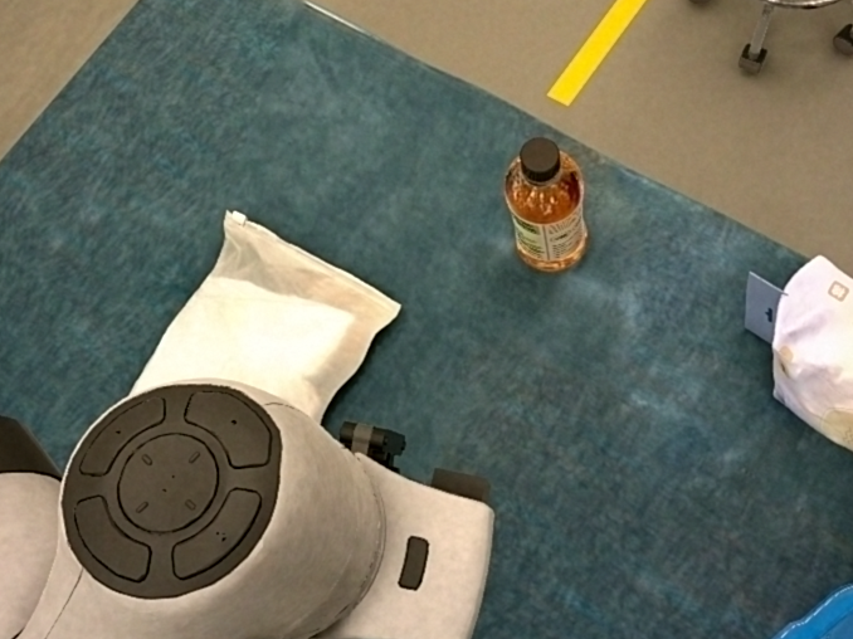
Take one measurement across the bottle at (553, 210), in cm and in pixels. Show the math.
True size ~ 5.8 cm
Edges: (512, 216), (582, 207)
Apparent size = sqrt((582 - 512)**2 + (216 - 207)**2) = 71 px
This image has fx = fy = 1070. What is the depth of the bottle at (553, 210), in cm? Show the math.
Depth = focal length * true size / apparent size = 1070 * 5.8 / 71 = 87.4 cm
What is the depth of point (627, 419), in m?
0.922
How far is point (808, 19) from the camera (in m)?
1.916
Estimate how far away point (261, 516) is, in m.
0.336
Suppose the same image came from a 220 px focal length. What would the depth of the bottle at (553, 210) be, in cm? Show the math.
Depth = focal length * true size / apparent size = 220 * 5.8 / 71 = 18.0 cm
